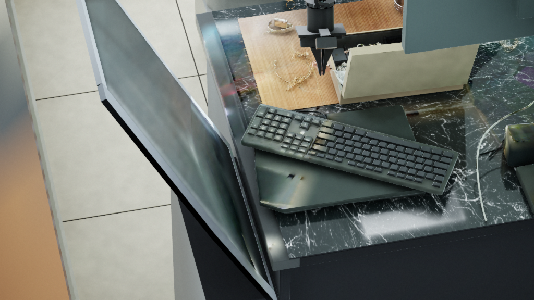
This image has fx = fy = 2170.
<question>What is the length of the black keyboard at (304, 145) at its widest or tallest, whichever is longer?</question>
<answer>0.44 meters</answer>
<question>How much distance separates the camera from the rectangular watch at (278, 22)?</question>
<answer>4.80 meters</answer>
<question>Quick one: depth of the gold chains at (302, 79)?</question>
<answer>4.69 meters</answer>
